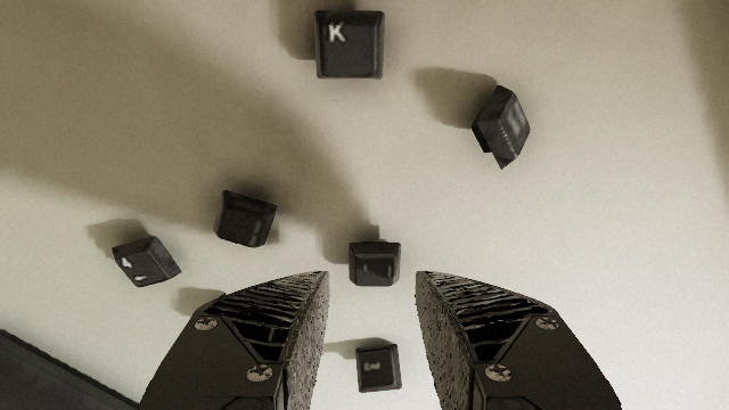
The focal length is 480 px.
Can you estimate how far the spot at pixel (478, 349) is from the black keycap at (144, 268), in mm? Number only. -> 118
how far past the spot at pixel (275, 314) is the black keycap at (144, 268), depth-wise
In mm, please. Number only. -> 49
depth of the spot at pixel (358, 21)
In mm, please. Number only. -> 119
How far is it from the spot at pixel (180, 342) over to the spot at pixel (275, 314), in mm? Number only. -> 22
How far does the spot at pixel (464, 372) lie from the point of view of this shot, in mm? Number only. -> 96
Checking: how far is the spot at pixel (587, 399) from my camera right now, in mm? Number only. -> 82
